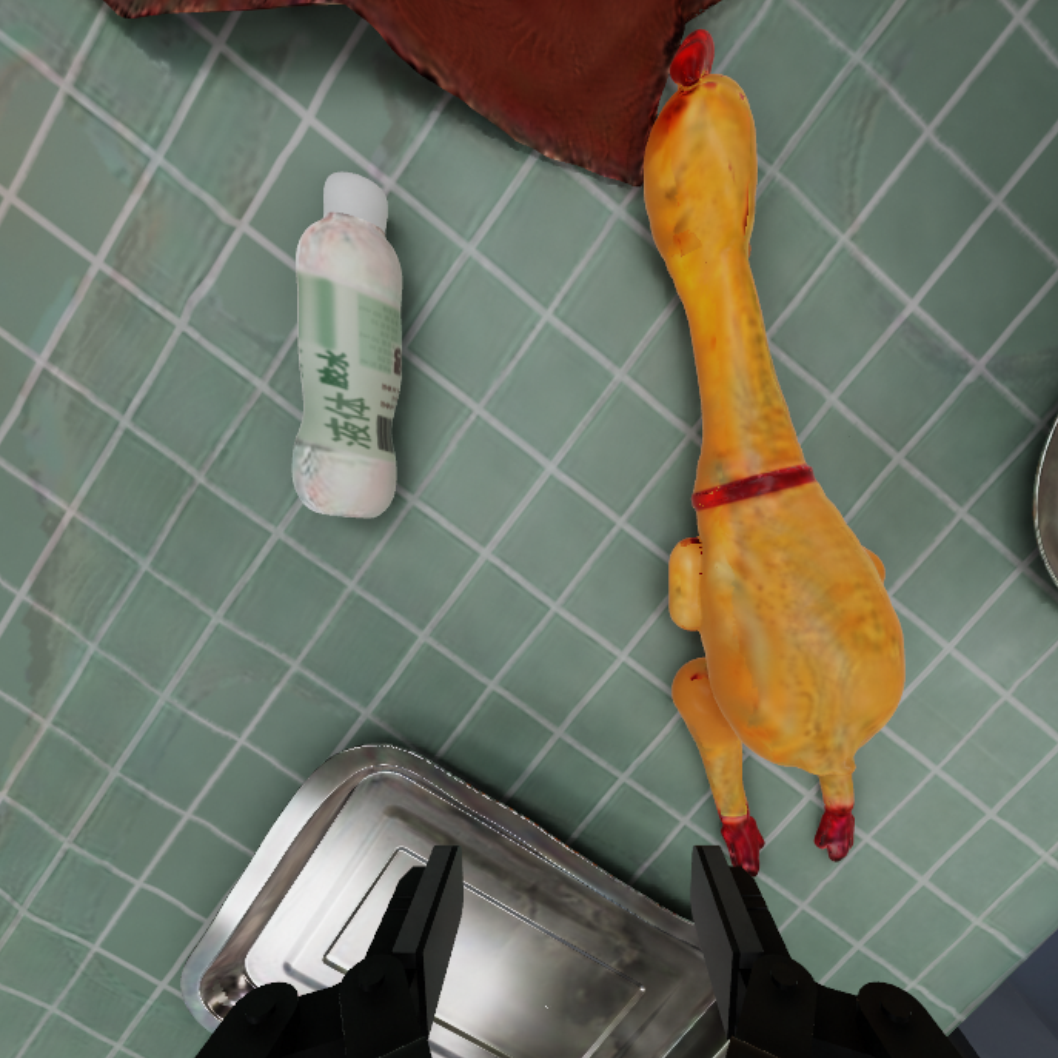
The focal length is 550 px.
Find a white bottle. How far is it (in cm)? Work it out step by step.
Position in the image: (367, 310)
Edges: (345, 517), (350, 215)
Size in the image = √((350 - 345)² + (517 - 215)²) = 302 px
Physical size ≈ 10.4 cm
Depth = focal length × physical size / size in the image = 550 × 10.4 / 302 = 18.9 cm
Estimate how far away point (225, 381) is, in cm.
22.7
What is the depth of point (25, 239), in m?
0.217
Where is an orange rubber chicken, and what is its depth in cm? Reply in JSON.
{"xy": [833, 683], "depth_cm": 18.1}
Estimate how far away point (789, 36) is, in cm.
20.5
